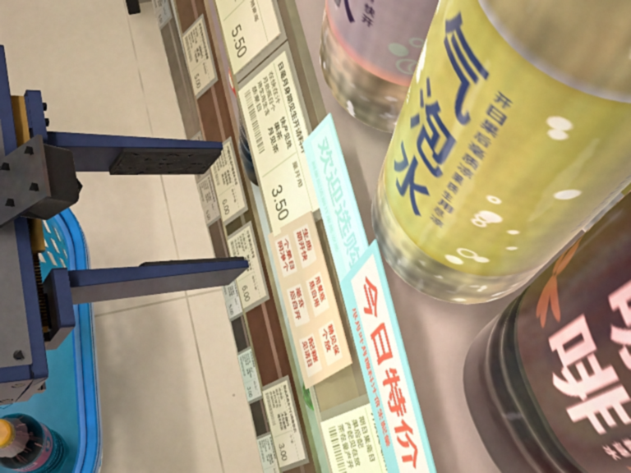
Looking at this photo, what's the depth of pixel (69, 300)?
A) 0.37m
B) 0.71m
A) 0.37m

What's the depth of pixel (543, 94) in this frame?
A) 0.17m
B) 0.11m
A) 0.17m

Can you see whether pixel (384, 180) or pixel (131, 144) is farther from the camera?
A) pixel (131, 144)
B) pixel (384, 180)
A) pixel (131, 144)

